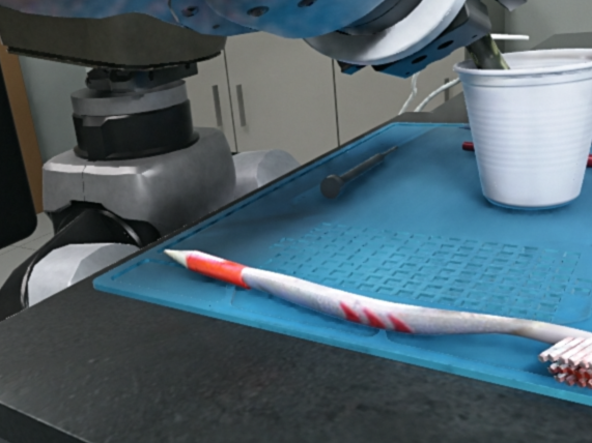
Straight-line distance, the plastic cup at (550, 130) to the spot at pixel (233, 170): 0.283 m.
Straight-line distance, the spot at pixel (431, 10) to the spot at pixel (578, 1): 2.058 m.
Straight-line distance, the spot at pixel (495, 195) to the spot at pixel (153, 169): 0.225 m.
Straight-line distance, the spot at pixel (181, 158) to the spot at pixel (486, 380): 0.310 m.
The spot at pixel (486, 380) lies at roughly 0.185 m from the camera.
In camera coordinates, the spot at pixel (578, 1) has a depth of 1.978 m.
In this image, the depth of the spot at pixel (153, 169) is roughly 0.425 m.
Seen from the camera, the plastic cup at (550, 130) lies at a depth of 0.280 m.
